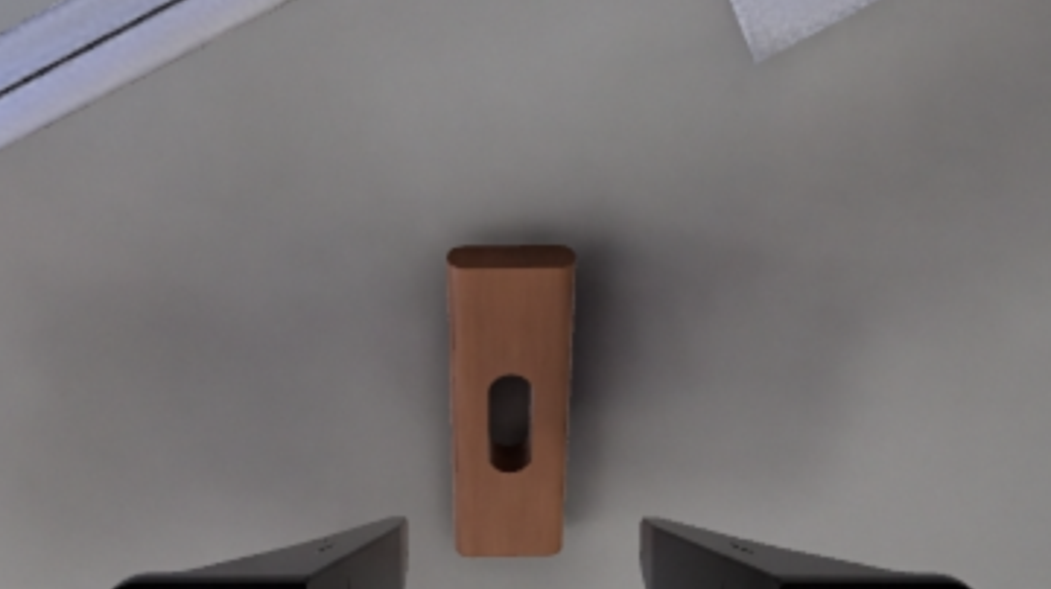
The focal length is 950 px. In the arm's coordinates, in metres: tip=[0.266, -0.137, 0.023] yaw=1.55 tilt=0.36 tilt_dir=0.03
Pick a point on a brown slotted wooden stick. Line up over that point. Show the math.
Brown slotted wooden stick: pixel (506, 328)
Going straight down, the gripper lands at: (515, 401)
Offset right in the picture ≈ -0.003 m
Offset up in the picture ≈ 0.030 m
Picture right, in the arm's axes = (cos(yaw), sin(yaw)) = (cos(1.55), sin(1.55)) = (0.021, 1.000)
Picture up, in the arm's axes = (-sin(yaw), cos(yaw)) = (-1.000, 0.021)
Move = offset right * picture right + offset up * picture up = -0.003 * (0.021, 1.000) + 0.030 * (-1.000, 0.021) = (-0.030, -0.002) m
Goal = tip + move = (0.266, -0.137) + (-0.030, -0.002) = (0.236, -0.139) m
Length of the move = sqrt((-0.030)^2 + (-0.002)^2) = 0.030 m
Already lined up (within 0.02 m)? 0.030 >= 0.02, so no
